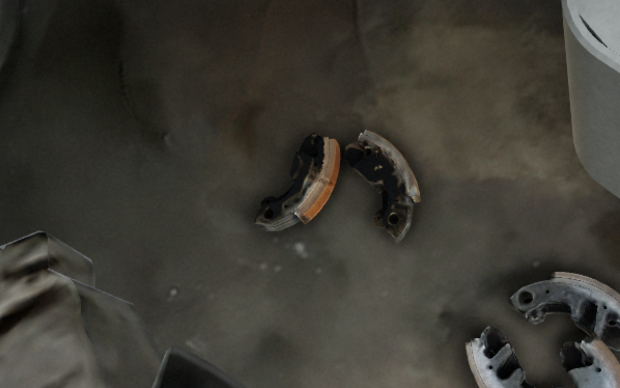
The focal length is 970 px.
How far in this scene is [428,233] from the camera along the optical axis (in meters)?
0.719

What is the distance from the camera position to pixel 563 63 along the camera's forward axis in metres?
0.732

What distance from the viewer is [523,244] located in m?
0.696

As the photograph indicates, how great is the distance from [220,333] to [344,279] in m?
0.105

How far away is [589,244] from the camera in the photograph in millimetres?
682

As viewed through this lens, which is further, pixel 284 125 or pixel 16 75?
pixel 16 75

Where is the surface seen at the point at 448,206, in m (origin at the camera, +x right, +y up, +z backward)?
(0.103, -0.010, -0.721)

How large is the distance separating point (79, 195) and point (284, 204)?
191mm

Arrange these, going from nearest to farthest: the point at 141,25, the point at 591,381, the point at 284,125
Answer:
1. the point at 591,381
2. the point at 284,125
3. the point at 141,25

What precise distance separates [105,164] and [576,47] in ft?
1.487

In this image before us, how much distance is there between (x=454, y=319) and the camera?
0.692m

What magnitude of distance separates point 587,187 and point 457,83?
0.427 feet

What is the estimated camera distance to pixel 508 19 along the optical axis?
29.81 inches

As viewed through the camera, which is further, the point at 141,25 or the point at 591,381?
the point at 141,25

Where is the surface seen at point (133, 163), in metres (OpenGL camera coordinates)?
(-0.147, 0.025, -0.812)

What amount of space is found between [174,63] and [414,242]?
0.266 metres

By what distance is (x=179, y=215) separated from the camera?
0.784m

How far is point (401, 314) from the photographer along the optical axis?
704 mm

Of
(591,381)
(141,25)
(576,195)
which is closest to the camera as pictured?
(591,381)

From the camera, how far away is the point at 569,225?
0.691 meters

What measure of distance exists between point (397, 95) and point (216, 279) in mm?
202

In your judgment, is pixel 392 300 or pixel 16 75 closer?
pixel 392 300

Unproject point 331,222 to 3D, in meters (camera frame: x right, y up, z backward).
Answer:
(0.016, -0.022, -0.744)
